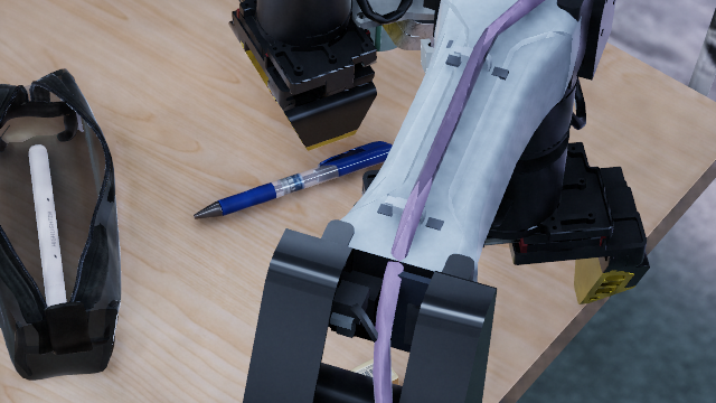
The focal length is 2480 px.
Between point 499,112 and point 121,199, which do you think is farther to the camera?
point 121,199

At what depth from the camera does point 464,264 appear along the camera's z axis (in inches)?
39.41

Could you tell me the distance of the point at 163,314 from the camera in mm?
1558

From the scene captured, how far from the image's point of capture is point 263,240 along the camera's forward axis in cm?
159.7

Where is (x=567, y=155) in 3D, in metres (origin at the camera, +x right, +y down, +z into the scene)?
(0.110, -0.024, 1.301)

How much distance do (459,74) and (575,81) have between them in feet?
0.457

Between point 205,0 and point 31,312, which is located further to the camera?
point 205,0

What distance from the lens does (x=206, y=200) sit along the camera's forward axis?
5.305 feet

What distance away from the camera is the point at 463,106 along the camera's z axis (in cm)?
104.9

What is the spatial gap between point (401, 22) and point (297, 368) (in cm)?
55.0

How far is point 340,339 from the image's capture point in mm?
1548

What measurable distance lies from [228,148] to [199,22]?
0.116 m

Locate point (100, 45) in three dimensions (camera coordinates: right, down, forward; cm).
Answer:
(-17.7, -10.7, 170.2)

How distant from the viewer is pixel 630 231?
4.229 ft

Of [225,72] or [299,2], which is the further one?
[225,72]

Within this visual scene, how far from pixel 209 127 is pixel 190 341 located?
7.00 inches

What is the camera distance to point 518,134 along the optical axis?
3.548 feet
